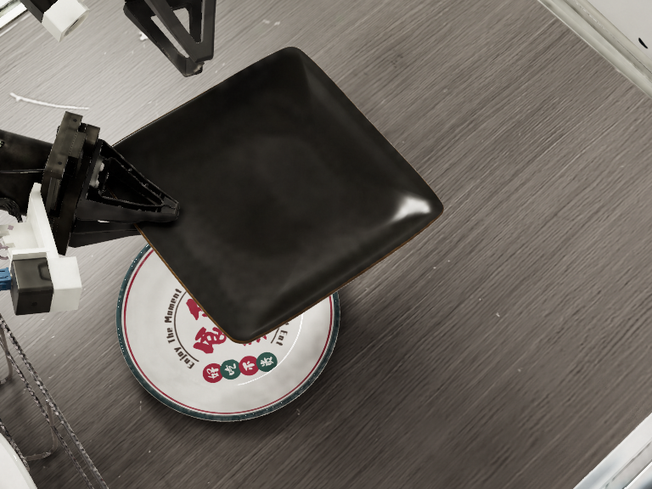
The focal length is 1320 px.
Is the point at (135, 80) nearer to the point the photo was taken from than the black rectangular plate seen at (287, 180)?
No
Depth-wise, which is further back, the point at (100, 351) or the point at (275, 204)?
The point at (100, 351) is further away.
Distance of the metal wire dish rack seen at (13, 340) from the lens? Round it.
Maybe 108 cm.
